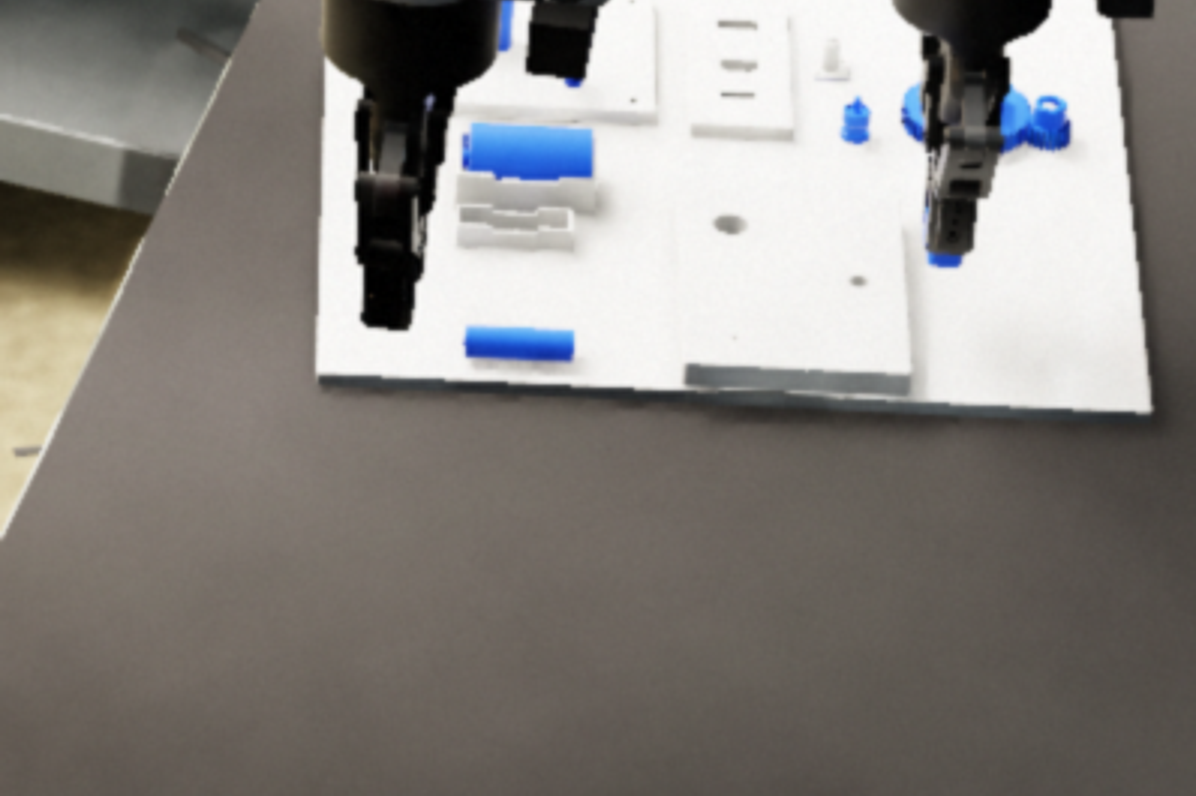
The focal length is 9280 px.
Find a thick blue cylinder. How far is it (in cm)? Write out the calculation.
Position in the image: (575, 145)
Edge pixels: (462, 151), (591, 151)
Apparent size = 591 - 462 = 129 px
True size ≈ 6.0 cm
Depth = focal length * true size / apparent size = 9280 * 6.0 / 129 = 431.6 cm
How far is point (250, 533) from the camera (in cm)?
413.2
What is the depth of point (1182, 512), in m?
4.217
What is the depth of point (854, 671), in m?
4.088
